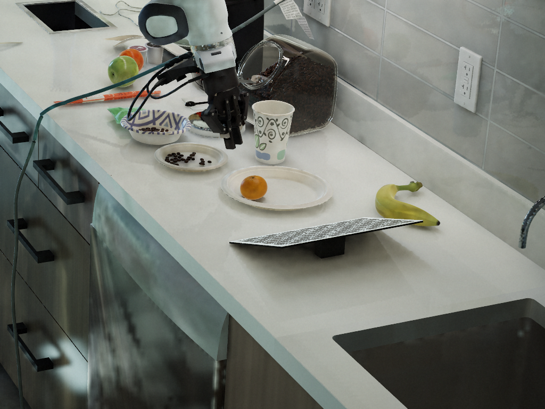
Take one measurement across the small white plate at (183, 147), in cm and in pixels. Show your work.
Physical size ≈ 15.4 cm
Endpoints: (154, 157), (228, 157)
Size in pixels = 228 − 154 = 74 px
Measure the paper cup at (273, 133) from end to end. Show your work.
Physical size ≈ 13.7 cm
Endpoints: (273, 100), (273, 163)
Size in pixels = 163 − 100 = 63 px
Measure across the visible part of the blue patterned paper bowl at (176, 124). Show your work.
Physical size ≈ 14.6 cm
Endpoints: (123, 127), (191, 127)
Size in pixels = 191 − 123 = 68 px
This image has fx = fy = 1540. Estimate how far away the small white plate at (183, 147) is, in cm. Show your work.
Distance = focal length × physical size / size in pixels = 1540 × 15.4 / 74 = 320.5 cm
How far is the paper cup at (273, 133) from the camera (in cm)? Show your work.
Distance = focal length × physical size / size in pixels = 1540 × 13.7 / 63 = 334.9 cm
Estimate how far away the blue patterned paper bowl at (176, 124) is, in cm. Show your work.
Distance = focal length × physical size / size in pixels = 1540 × 14.6 / 68 = 330.6 cm
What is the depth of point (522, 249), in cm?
289.2
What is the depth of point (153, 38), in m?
3.07
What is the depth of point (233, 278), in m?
2.73
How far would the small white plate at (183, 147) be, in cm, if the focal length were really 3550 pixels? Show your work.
Distance = focal length × physical size / size in pixels = 3550 × 15.4 / 74 = 738.8 cm
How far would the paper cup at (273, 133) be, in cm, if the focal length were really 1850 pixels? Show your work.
Distance = focal length × physical size / size in pixels = 1850 × 13.7 / 63 = 402.3 cm
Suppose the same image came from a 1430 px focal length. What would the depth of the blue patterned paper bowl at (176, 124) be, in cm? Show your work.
Distance = focal length × physical size / size in pixels = 1430 × 14.6 / 68 = 307.0 cm
